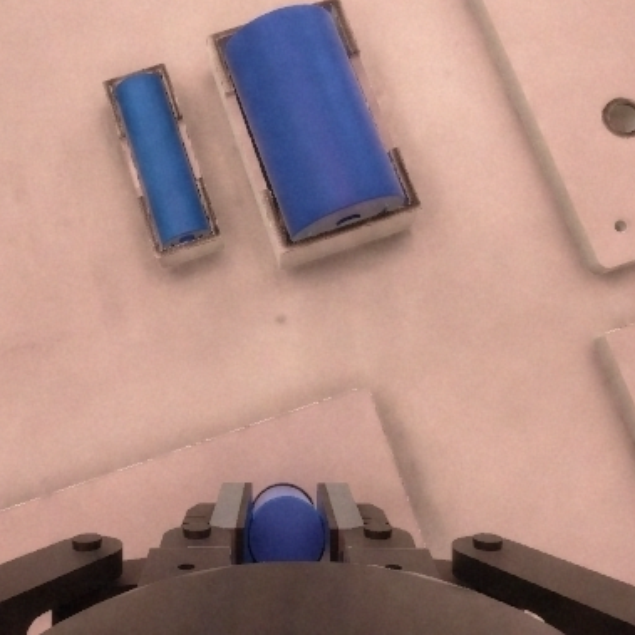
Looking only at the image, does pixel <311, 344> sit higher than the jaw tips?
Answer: Yes
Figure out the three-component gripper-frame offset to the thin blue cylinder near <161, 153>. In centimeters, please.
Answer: 3.4 centimeters left, 9.1 centimeters up, 4.3 centimeters forward
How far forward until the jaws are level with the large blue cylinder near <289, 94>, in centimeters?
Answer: Around 2.8 centimeters
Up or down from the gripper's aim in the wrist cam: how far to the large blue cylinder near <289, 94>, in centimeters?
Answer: 10.4 centimeters up
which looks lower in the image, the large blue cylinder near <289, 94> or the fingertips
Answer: The fingertips
